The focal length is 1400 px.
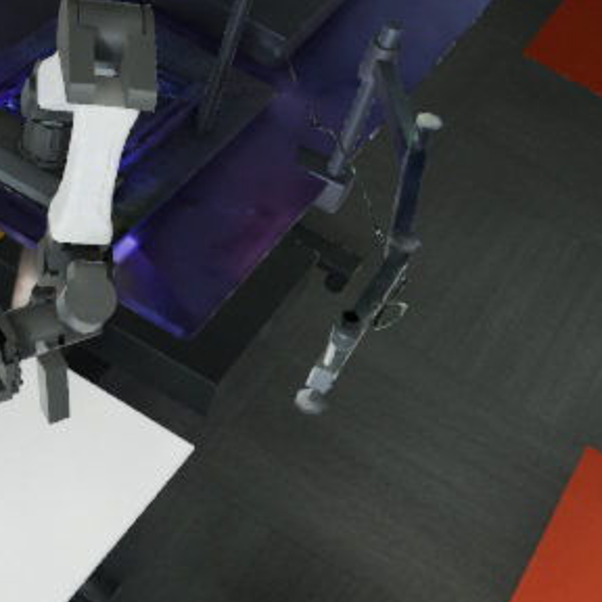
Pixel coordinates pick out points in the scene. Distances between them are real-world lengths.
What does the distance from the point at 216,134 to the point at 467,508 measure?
3.466 ft

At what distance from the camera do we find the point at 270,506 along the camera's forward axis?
8.357ft

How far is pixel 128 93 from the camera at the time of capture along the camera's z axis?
4.661 feet

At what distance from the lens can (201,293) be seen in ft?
5.75

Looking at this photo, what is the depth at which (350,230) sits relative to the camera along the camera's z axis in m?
3.16

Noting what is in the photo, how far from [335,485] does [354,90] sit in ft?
2.68

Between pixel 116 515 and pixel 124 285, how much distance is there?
31.6 centimetres

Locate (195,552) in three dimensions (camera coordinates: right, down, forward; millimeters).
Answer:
(-185, 442, 2427)

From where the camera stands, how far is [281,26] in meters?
2.10

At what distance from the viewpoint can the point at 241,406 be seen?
2699mm

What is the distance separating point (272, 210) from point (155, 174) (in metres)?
0.17

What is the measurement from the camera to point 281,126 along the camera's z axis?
2038 millimetres

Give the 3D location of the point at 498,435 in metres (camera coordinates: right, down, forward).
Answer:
(0.400, 0.274, 2.843)

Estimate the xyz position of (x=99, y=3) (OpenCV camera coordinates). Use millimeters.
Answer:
(-206, -302, 1446)

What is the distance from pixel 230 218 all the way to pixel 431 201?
150.6 cm

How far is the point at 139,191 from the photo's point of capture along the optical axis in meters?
1.82

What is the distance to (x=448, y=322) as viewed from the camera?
303.8 cm
